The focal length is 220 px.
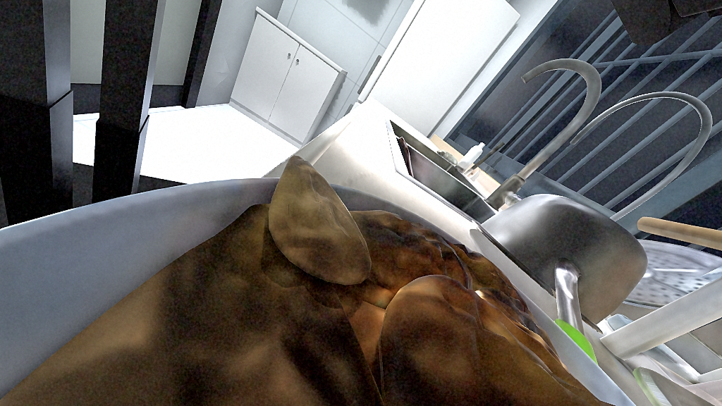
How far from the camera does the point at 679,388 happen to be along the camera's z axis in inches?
4.46

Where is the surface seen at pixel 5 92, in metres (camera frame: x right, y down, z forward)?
(-0.474, -0.147, 0.294)

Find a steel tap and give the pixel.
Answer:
(500, 194)

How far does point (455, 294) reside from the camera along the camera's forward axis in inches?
2.17

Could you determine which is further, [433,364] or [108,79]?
[108,79]

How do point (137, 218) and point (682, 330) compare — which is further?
point (682, 330)

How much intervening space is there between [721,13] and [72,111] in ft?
2.72

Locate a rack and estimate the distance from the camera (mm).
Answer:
(708,299), 197 mm

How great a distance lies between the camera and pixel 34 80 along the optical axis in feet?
0.97

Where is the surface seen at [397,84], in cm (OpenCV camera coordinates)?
(27.3, -89.2, 165.7)

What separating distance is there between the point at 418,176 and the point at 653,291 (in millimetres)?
467

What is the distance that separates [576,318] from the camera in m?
0.16

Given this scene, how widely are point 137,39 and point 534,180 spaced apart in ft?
3.26

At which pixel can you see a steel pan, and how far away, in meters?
(609, 262), 0.191 meters

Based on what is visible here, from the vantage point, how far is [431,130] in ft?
5.89

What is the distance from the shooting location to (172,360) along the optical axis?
0.03 metres

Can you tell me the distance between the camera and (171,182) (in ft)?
2.53

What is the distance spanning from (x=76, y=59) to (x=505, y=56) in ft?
7.22

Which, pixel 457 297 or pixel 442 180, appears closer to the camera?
pixel 457 297

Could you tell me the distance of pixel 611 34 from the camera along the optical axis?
2.525 ft
